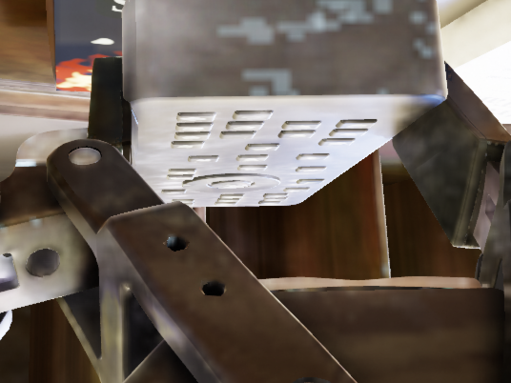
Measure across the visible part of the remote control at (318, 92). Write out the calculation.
Physical span ~ 5.6 cm
Endpoints: (123, 94), (446, 91)
Apparent span = sqrt((446 - 123)**2 + (94 - 91)**2) = 323 px
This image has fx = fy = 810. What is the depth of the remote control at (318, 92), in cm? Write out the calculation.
Distance = focal length * physical span / apparent span = 810 * 5.6 / 323 = 14.0 cm
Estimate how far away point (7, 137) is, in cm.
48.1
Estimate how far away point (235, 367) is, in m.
0.078
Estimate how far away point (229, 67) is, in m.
0.140
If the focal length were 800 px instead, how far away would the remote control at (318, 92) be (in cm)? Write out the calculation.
Distance = focal length * physical span / apparent span = 800 * 5.6 / 323 = 13.9 cm
